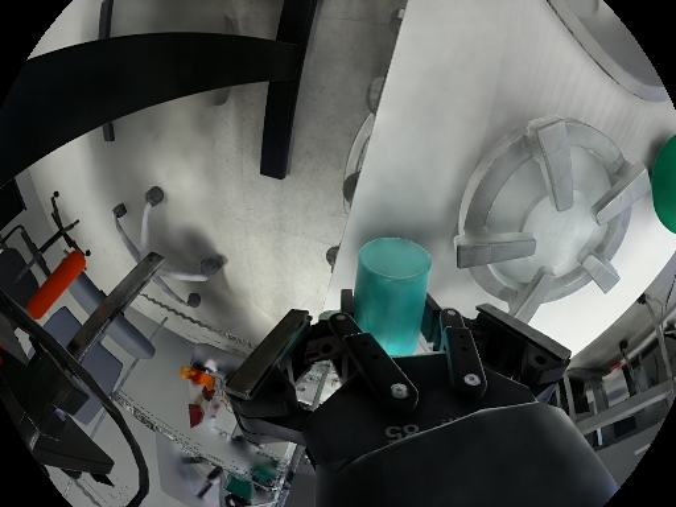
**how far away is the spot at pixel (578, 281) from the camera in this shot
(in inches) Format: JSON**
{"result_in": 4.8}

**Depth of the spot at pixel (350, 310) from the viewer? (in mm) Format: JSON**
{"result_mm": 133}

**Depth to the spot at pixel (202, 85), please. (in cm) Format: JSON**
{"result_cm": 22.9}

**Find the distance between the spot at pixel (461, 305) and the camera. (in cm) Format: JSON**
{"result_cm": 18.0}

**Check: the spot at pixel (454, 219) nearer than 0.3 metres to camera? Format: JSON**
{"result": true}

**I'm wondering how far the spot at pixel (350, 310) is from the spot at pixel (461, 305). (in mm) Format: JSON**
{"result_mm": 102}

